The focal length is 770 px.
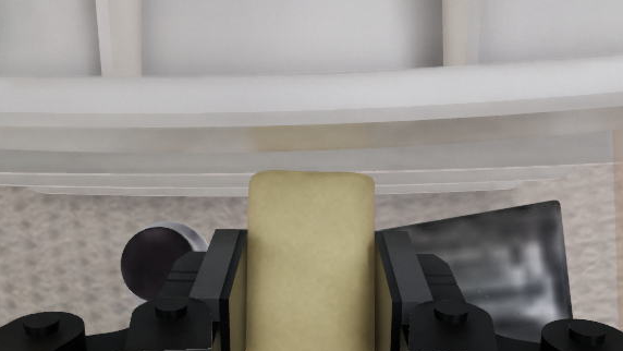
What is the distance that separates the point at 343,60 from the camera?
14.4 centimetres

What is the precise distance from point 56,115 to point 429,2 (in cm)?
7.0

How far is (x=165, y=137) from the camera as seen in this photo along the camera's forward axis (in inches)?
5.15

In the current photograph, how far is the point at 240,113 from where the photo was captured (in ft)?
0.40

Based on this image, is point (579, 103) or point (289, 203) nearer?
point (579, 103)

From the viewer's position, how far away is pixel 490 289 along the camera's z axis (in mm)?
187

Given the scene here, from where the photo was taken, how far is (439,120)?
123 millimetres

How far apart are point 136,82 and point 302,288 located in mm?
54

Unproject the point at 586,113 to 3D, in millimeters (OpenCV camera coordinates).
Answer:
(44, -10, 126)

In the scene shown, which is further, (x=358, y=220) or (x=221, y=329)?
(x=358, y=220)

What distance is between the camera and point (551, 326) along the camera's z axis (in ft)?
0.37

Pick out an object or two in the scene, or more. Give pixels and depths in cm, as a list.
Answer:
- yellow sponge (294, 304): 15.0 cm

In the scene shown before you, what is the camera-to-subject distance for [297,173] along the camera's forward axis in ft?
0.51

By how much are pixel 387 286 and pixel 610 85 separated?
0.155 ft

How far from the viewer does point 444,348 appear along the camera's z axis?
0.11 m

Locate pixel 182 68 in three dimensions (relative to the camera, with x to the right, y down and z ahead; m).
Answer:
(-0.024, -0.020, 0.143)
